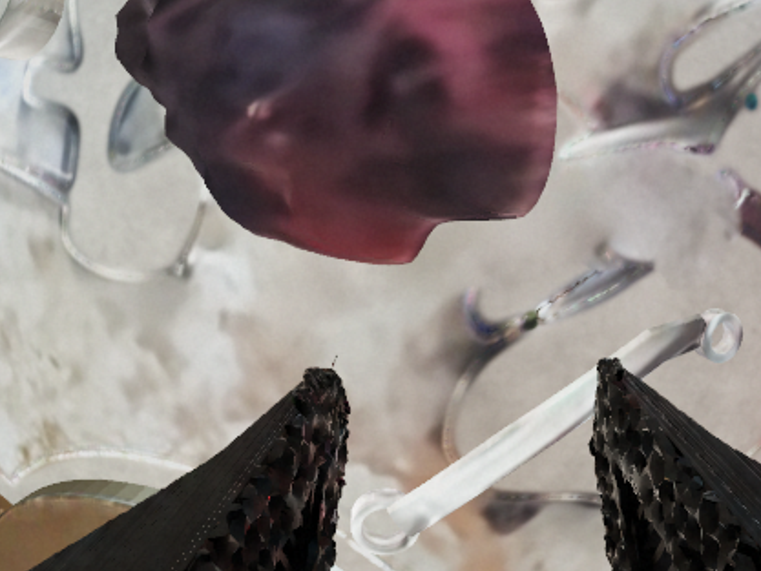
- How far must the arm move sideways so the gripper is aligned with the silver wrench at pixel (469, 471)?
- The arm's lateral step to align the jaws with the silver wrench at pixel (469, 471) is 0.003 metres to the right.
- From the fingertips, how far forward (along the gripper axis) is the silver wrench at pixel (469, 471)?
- For the fingertips to be even with the silver wrench at pixel (469, 471), the arm must advance 0.059 metres.
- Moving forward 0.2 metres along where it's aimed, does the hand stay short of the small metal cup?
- No.
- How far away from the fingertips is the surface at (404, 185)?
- The separation between the fingertips and the surface at (404, 185) measures 0.099 metres.
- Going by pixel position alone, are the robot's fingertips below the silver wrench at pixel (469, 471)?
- No.
